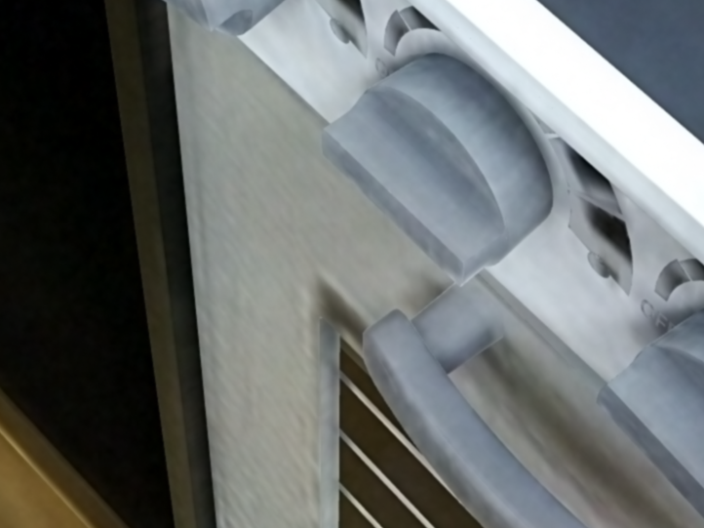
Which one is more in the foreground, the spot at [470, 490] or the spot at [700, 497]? The spot at [700, 497].
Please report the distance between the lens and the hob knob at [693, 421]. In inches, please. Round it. 17 inches.
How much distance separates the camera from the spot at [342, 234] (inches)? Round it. 22 inches.
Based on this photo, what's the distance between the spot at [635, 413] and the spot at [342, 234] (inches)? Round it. 6 inches.
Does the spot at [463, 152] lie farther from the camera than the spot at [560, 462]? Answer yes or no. No.
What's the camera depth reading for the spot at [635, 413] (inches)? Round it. 17 inches.
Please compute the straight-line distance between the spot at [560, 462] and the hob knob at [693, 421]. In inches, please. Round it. 4 inches.
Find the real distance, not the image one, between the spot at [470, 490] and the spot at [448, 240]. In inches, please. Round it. 3 inches.
